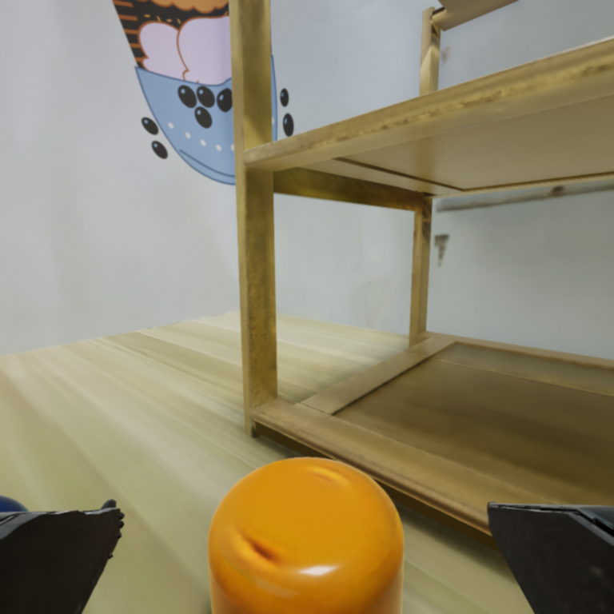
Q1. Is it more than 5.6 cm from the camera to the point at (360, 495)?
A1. Yes

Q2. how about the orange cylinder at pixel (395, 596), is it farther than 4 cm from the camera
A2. Yes

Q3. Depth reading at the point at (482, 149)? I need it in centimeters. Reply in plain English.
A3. Depth: 16.5 cm.

